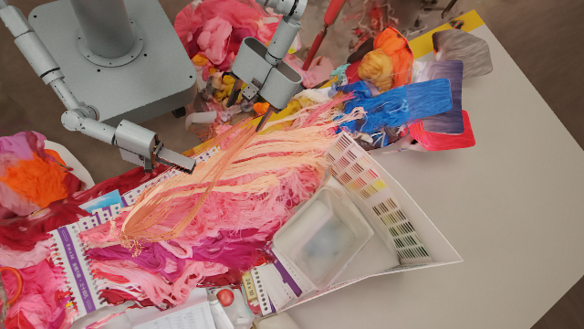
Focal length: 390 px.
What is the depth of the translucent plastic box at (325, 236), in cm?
119.8
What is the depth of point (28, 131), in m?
1.696
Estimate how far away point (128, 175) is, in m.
1.219
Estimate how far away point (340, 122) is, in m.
1.356
